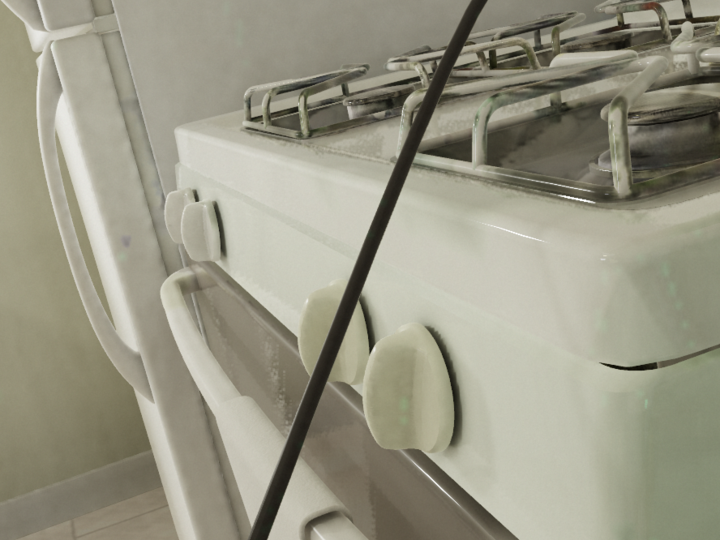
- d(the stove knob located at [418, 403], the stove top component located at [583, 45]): 59 centimetres
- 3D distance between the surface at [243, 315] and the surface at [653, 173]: 39 centimetres
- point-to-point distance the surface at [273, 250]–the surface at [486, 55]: 52 centimetres
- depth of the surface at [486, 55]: 102 centimetres
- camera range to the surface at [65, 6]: 91 centimetres
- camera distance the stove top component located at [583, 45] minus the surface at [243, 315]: 13 centimetres
